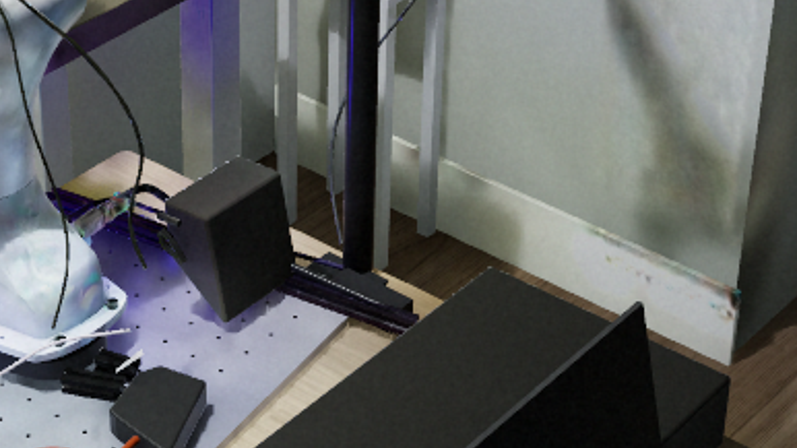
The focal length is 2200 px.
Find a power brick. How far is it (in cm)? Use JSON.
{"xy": [168, 401], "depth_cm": 220.2}
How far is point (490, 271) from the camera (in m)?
2.34
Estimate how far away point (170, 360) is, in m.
2.31
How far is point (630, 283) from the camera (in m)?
3.62
